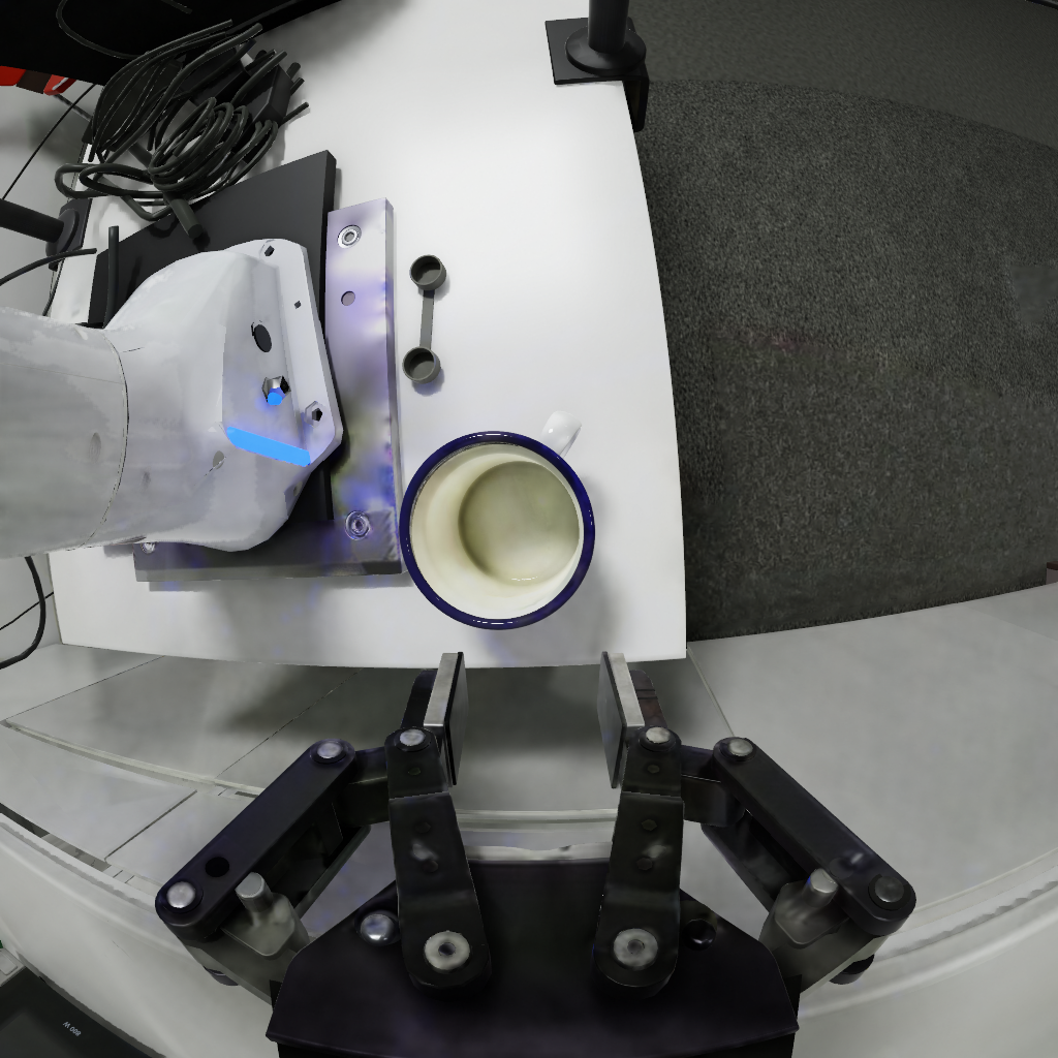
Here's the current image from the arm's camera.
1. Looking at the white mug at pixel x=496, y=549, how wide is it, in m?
Roughly 0.092 m.
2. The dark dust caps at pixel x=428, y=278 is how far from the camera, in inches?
Close to 12.5 in.
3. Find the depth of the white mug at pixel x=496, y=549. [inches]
Roughly 12.8 in.
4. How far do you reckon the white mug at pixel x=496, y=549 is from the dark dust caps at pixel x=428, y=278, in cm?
Roughly 18.4 cm.
